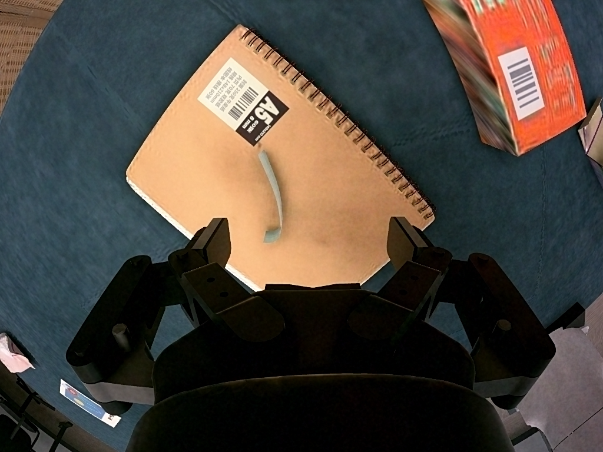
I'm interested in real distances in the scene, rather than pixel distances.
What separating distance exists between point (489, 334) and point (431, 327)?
23 mm

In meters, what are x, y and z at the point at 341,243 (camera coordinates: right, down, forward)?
(0.031, 0.014, 0.227)

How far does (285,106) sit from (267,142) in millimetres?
28

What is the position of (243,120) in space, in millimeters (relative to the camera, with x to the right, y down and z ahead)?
(-40, -73, 189)

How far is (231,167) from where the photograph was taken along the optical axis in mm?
203

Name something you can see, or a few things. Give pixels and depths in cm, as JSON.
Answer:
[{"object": "orange box", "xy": [523, 45], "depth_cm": 12.5}, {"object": "curled strip", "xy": [264, 160], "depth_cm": 19.1}]

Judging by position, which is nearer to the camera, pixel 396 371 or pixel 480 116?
pixel 396 371

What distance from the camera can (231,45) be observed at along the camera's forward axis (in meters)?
0.167

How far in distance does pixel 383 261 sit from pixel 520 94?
16.8 centimetres

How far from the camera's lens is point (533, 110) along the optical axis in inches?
5.61

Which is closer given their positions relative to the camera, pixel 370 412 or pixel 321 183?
pixel 370 412

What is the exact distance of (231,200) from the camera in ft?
0.701

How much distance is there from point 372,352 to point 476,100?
20.4 cm

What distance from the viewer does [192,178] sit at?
20.6 cm

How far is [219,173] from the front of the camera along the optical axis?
0.672ft

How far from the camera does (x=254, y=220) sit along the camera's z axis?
0.220 m

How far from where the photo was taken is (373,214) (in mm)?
217

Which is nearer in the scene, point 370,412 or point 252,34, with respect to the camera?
point 370,412
